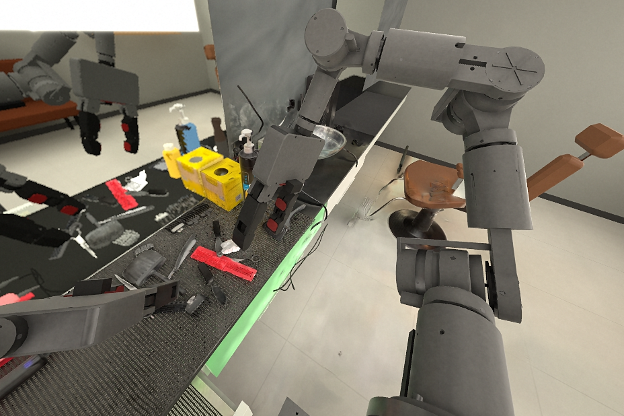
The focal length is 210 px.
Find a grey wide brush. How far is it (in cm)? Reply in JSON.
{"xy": [150, 264], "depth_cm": 58.2}
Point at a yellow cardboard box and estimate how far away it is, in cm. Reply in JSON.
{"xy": [226, 194], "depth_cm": 73.9}
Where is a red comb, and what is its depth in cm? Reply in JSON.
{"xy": [216, 262], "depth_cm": 62.2}
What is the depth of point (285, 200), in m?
0.56
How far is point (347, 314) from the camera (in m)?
1.50
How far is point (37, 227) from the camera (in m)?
0.44
